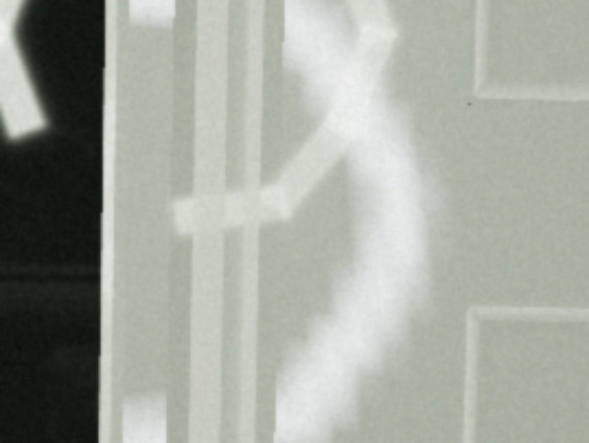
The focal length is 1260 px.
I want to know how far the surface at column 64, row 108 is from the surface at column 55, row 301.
0.020 m

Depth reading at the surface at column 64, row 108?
0.131 m

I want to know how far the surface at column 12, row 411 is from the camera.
0.133 m

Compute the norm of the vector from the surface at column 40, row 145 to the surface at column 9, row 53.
0.010 m

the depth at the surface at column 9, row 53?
0.130 m

